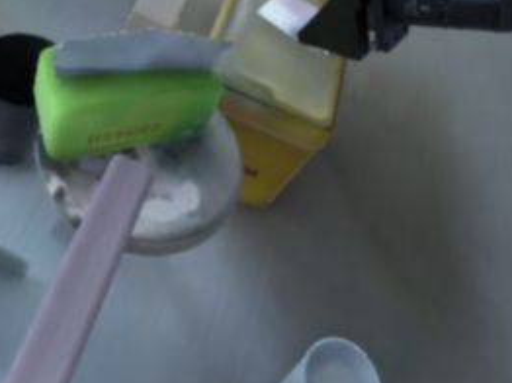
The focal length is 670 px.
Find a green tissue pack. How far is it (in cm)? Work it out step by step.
Pixel: (92, 49)
Endpoints: (53, 55), (232, 46)
Span in pixels = √((232 - 53)² + (55 - 46)²) = 179 px
Actual span ≈ 13.2 cm
Distance from the camera = focal length · actual span / span in pixels = 670 · 13.2 / 179 = 49.4 cm
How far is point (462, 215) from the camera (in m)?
0.892
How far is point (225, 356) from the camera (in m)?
0.637
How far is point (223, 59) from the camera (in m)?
0.651
